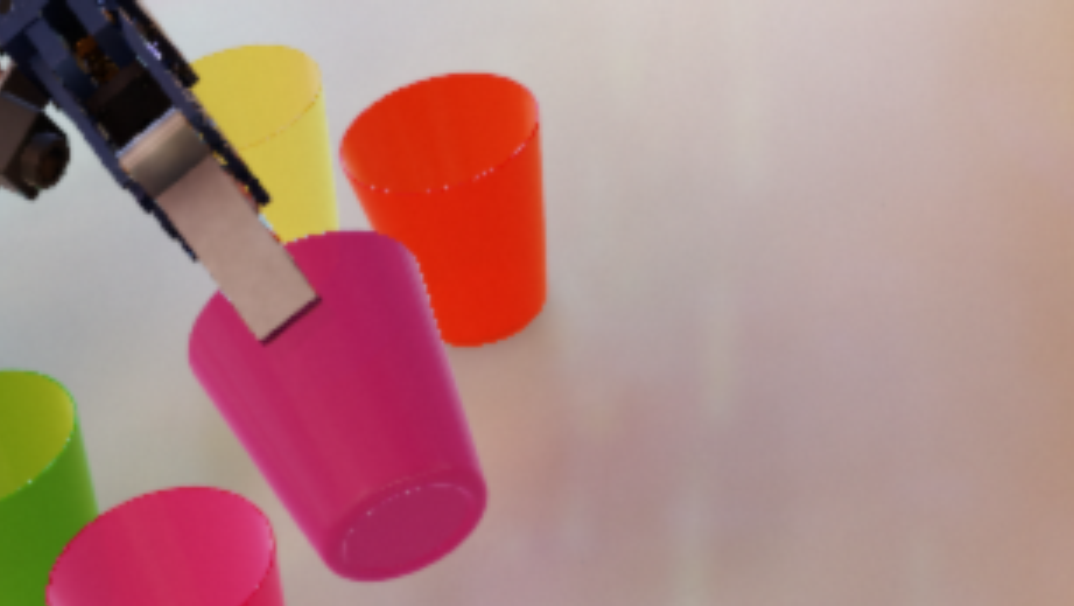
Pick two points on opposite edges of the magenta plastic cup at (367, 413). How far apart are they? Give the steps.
Actual size ≈ 8.3 cm
Edge pixels: (304, 316), (455, 549)
Apparent size = √((455 − 304)² + (549 − 316)²) = 278 px
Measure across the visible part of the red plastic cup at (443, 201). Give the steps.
Actual size ≈ 10.4 cm
Edge pixels: (437, 77), (451, 346)
Apparent size = √((451 − 437)² + (346 − 77)²) = 269 px
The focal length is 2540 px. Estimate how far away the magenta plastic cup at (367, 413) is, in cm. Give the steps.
Distance = focal length × actual size / apparent size = 2540 × 8.3 / 278 = 75.8 cm
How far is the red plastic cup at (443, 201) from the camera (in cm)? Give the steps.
Distance = focal length × actual size / apparent size = 2540 × 10.4 / 269 = 98.2 cm
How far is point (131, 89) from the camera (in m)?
0.761
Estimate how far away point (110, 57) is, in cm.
75.6
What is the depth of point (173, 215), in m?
0.754
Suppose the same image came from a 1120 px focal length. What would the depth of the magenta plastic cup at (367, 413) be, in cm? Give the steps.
Distance = focal length × actual size / apparent size = 1120 × 8.3 / 278 = 33.4 cm
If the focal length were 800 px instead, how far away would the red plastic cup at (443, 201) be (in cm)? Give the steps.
Distance = focal length × actual size / apparent size = 800 × 10.4 / 269 = 30.9 cm
